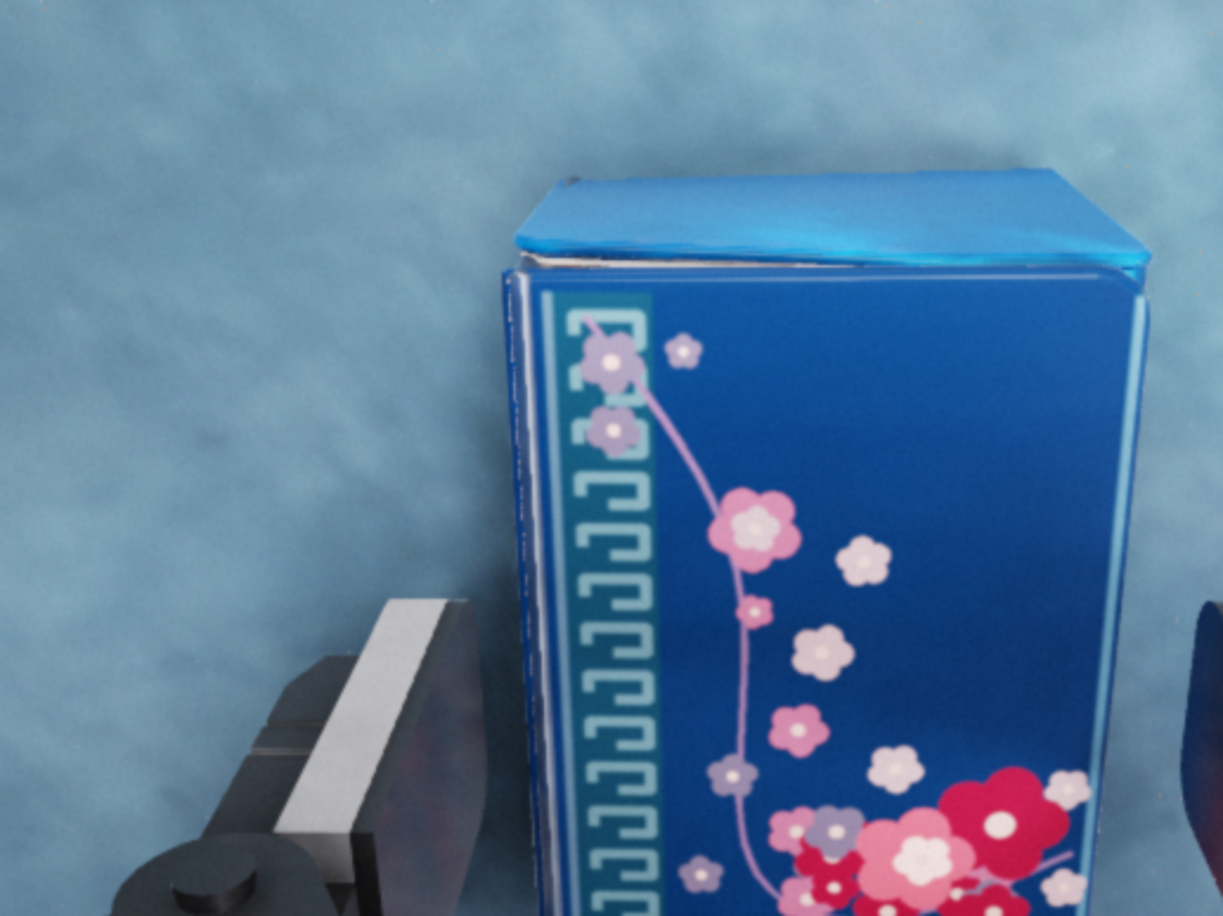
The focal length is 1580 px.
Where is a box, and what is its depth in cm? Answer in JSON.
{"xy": [774, 531], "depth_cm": 13.7}
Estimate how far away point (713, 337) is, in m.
0.130
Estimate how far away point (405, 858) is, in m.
0.113
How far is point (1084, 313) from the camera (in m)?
0.129
